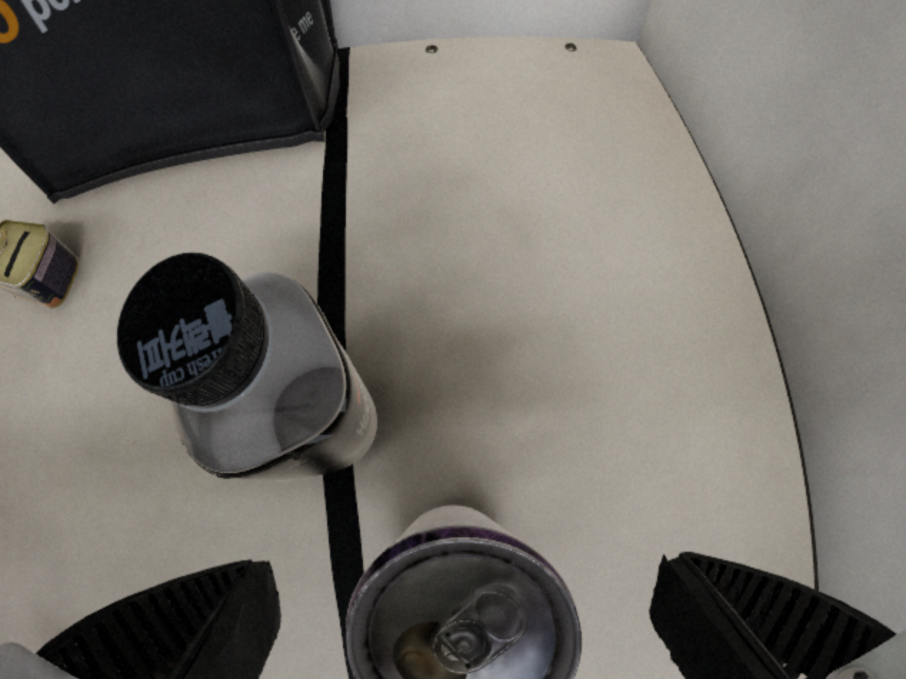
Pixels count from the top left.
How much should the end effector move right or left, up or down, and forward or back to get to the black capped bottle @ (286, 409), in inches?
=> 2.1 inches left, then 1.7 inches up, then 1.3 inches forward
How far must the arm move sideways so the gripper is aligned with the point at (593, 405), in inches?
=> 3.2 inches right
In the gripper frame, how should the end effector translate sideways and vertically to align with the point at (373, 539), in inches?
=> 1.8 inches left, then 2.5 inches down
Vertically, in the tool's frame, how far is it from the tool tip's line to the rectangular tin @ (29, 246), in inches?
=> 4.4 inches up
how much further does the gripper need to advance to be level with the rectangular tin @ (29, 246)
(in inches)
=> 6.3 inches
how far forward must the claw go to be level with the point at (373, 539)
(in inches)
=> 5.0 inches
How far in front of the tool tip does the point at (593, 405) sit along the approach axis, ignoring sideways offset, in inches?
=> 6.3 inches
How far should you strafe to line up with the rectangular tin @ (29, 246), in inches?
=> 13.2 inches left
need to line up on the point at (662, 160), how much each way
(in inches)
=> 6.8 inches right, then 7.1 inches up
